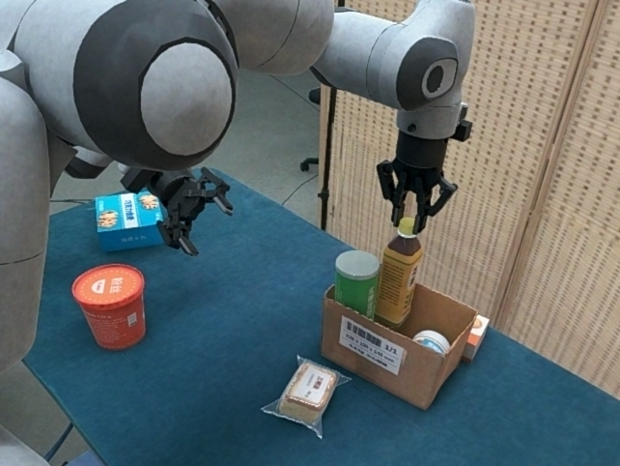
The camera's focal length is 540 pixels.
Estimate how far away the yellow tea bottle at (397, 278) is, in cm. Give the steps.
Physical size ≈ 6.8 cm
Endpoints: (380, 275), (416, 283)
Size in the image = √((416 − 380)² + (283 − 275)²) = 37 px
Depth = focal length × physical size / size in the image = 540 × 6.8 / 37 = 99.2 cm
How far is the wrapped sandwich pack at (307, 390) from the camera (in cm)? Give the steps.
Physical size ≈ 10.4 cm
Endpoints: (292, 420), (320, 365)
Size in the image = √((320 − 292)² + (420 − 365)²) = 62 px
Depth = focal length × physical size / size in the image = 540 × 10.4 / 62 = 90.6 cm
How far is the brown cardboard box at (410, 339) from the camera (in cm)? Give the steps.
Physical size ≈ 27.6 cm
Endpoints: (323, 296), (458, 363)
Size in the image = √((458 − 323)² + (363 − 296)²) = 151 px
Depth = focal length × physical size / size in the image = 540 × 27.6 / 151 = 98.7 cm
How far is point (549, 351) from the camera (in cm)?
170.9
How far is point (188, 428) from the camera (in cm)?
86.4
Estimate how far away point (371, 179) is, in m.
2.130
